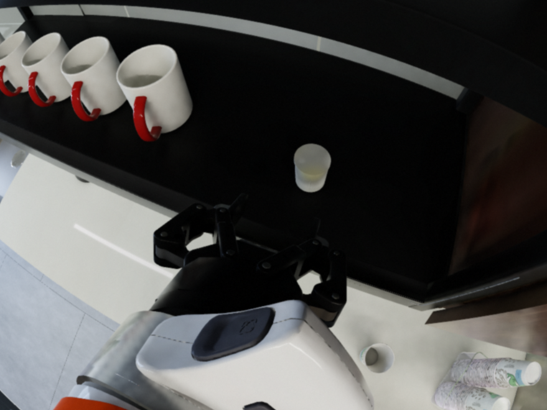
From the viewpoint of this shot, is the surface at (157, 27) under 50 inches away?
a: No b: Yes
b
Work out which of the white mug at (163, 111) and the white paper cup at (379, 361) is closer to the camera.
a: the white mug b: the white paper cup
a
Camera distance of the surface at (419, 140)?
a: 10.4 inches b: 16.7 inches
b
